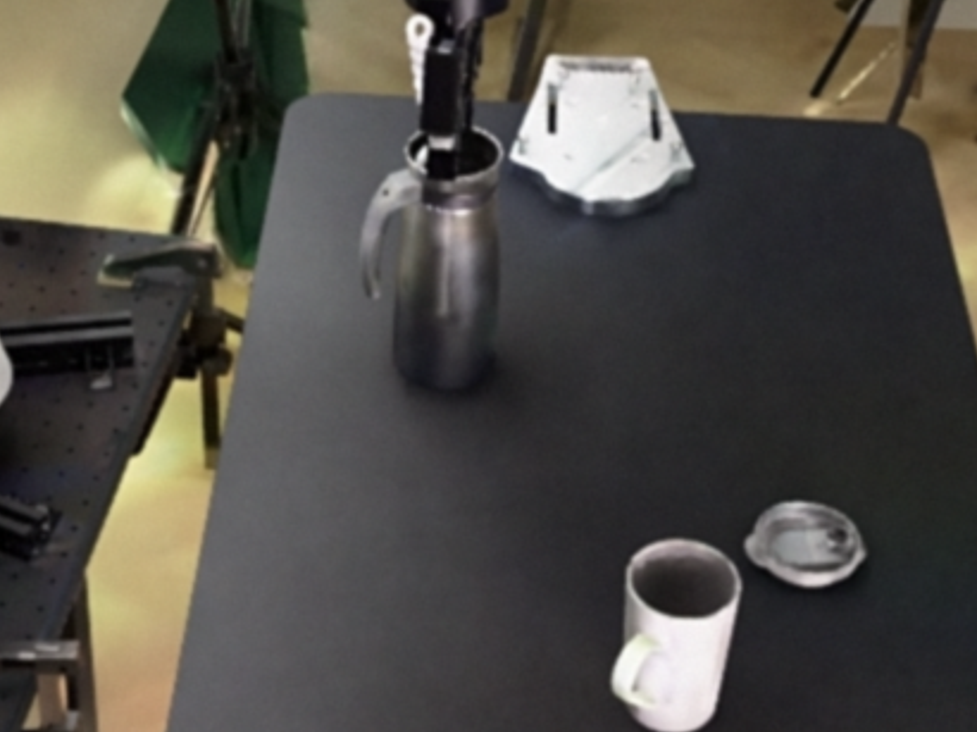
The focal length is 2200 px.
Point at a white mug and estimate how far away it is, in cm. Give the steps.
Location: (677, 587)
Edge pixels: (663, 731), (689, 541)
Size in pixels = sqrt((689 - 663)^2 + (731 - 541)^2) = 192 px
True size ≈ 14.6 cm
Distance = focal length * true size / size in pixels = 2200 * 14.6 / 192 = 167.3 cm
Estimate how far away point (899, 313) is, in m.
2.108
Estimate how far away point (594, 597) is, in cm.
177.8
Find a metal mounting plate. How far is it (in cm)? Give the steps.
Location: (601, 168)
Edge pixels: (517, 133), (681, 139)
Size in pixels = sqrt((681 - 517)^2 + (139 - 133)^2) = 164 px
True size ≈ 17.9 cm
Distance = focal length * true size / size in pixels = 2200 * 17.9 / 164 = 240.1 cm
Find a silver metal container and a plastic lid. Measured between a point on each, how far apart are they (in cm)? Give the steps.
Silver metal container: pixel (439, 356), depth ≈ 195.9 cm
Plastic lid: pixel (828, 537), depth ≈ 182.8 cm
Offset across the image ≈ 35.3 cm
Depth offset = 195.9 - 182.8 = 13.1 cm
Total distance = sqrt(offset across the image^2 + depth offset^2) = sqrt(35.3^2 + 13.1^2) = 37.7 cm
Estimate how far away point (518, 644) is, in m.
1.732
